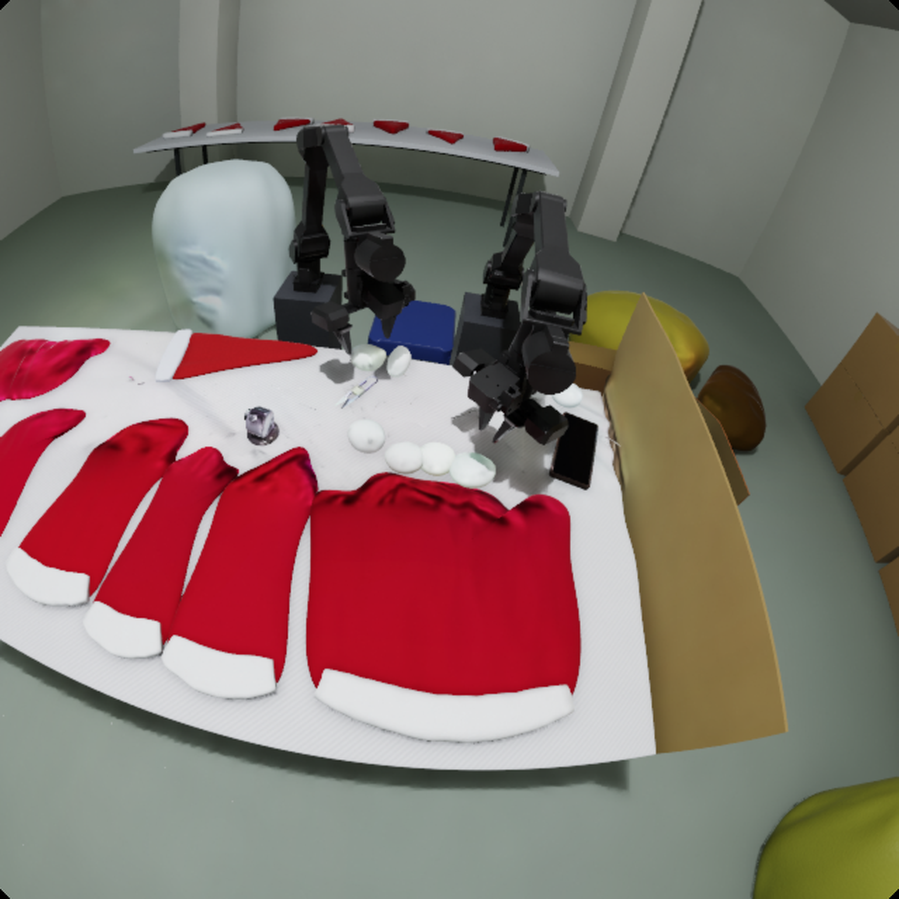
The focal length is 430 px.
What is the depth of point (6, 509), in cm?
46.8
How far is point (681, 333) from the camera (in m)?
1.72
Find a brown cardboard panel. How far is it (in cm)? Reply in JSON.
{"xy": [663, 474], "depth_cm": 61.6}
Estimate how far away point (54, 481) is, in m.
0.54
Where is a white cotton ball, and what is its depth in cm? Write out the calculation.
Location: (363, 436)
Endpoints: (347, 436), (384, 436)
Span in the image = 384 − 347 = 37 px
Physical span ≈ 5.9 cm
Distance from the camera = focal length × physical span / span in the image = 430 × 5.9 / 37 = 68.6 cm
